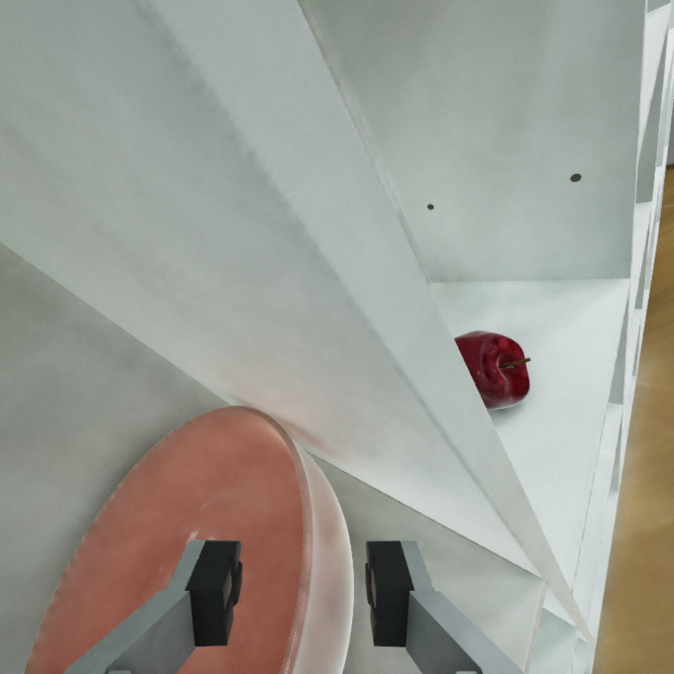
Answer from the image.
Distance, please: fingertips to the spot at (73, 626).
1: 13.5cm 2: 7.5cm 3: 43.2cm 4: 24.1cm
1: 13.5cm
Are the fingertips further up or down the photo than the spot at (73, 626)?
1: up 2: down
1: up
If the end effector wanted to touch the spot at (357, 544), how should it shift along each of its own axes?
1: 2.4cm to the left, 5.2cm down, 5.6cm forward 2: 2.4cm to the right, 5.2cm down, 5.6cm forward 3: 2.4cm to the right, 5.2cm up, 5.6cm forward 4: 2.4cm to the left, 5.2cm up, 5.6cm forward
2: 2.4cm to the right, 5.2cm down, 5.6cm forward
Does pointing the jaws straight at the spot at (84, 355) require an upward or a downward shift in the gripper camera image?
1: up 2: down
1: up
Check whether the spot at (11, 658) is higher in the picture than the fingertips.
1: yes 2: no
2: no
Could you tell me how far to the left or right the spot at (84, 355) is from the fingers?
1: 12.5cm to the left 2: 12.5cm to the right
1: 12.5cm to the left
